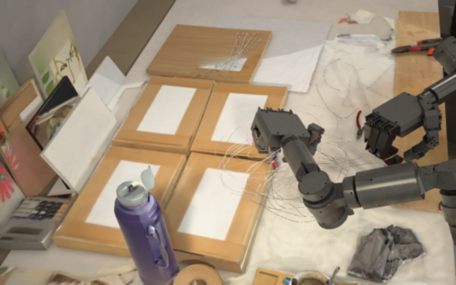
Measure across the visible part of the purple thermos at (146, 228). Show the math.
Physical size ≈ 9.0 cm
Opposite edges: (123, 235), (164, 224)
Size in the image = √((164 − 123)² + (235 − 224)²) = 42 px
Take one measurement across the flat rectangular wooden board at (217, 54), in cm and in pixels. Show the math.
Physical size ≈ 40.1 cm
Opposite edges: (158, 50), (262, 58)
Size in the image = √((262 − 158)² + (58 − 50)²) = 104 px
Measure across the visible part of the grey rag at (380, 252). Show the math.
Physical size ≈ 10.7 cm
Opposite edges: (367, 234), (395, 273)
Size in the image = √((395 − 367)² + (273 − 234)²) = 48 px
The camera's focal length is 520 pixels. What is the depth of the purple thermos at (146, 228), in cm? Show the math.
Depth = focal length × physical size ÷ size in the image = 520 × 9.0 ÷ 42 = 111.4 cm
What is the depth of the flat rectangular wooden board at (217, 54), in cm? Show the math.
Depth = focal length × physical size ÷ size in the image = 520 × 40.1 ÷ 104 = 200.5 cm
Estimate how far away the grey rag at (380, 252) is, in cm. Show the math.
Depth = focal length × physical size ÷ size in the image = 520 × 10.7 ÷ 48 = 115.9 cm
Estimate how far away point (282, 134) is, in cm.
112.6
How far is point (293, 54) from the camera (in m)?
1.892
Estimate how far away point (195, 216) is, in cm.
133.4
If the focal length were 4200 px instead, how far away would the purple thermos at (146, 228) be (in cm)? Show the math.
Depth = focal length × physical size ÷ size in the image = 4200 × 9.0 ÷ 42 = 900.0 cm
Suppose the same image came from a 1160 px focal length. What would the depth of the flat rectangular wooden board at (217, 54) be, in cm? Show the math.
Depth = focal length × physical size ÷ size in the image = 1160 × 40.1 ÷ 104 = 447.3 cm
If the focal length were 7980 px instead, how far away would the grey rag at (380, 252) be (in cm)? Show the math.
Depth = focal length × physical size ÷ size in the image = 7980 × 10.7 ÷ 48 = 1778.9 cm
